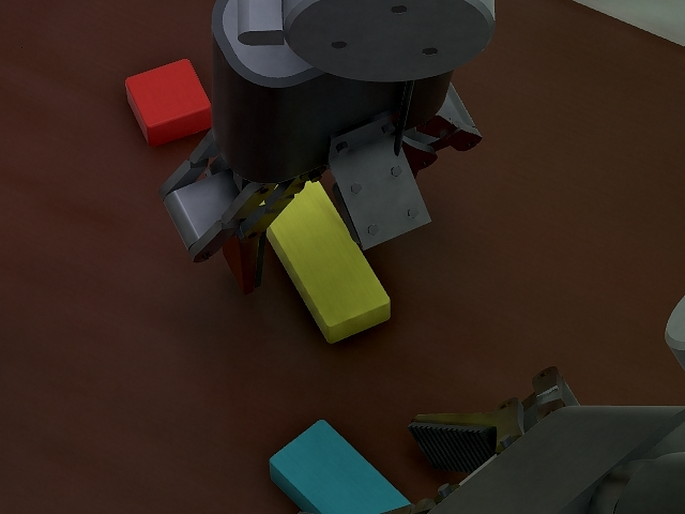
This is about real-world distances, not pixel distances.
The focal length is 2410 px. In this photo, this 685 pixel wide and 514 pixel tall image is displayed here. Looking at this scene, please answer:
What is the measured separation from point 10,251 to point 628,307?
0.26m

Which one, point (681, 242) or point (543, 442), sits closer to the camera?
point (543, 442)

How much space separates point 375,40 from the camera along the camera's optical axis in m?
0.64

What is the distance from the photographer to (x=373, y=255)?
100.3 cm

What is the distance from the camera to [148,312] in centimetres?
98.9

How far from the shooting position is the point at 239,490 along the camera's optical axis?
37.04 inches

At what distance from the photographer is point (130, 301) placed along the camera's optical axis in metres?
0.99

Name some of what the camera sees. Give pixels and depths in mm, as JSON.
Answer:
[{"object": "red block", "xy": [166, 118], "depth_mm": 1026}]

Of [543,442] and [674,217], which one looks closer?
[543,442]

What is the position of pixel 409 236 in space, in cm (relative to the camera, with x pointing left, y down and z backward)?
(-2.8, -0.9, -100.8)

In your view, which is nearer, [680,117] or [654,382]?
[654,382]

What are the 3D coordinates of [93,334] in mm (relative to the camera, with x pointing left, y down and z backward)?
(102, 32, -983)

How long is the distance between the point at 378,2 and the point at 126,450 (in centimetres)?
37.4

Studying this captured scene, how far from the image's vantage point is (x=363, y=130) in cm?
84.3

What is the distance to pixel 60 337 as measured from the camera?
3.224 feet

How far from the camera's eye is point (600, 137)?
1035 millimetres

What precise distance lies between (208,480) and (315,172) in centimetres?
14.3

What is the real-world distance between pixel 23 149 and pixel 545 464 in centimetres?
35.4
